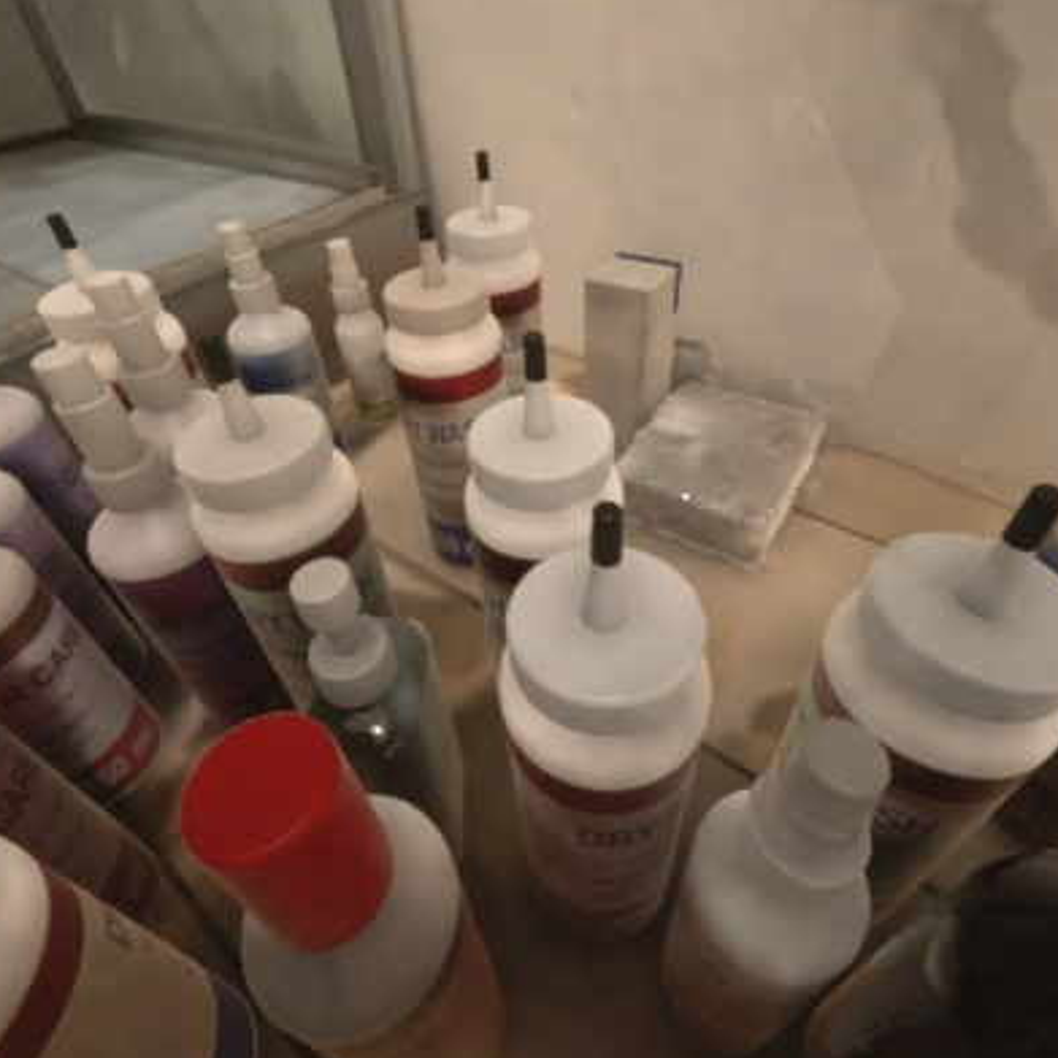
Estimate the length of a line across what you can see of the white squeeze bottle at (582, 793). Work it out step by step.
Real span ≈ 4.3 cm
Endpoints: (517, 789), (687, 801)
Span in pixels = √((687 − 517)² + (801 − 789)²) = 170 px
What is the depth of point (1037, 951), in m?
0.10
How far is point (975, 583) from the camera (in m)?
0.13
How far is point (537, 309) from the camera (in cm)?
34.5
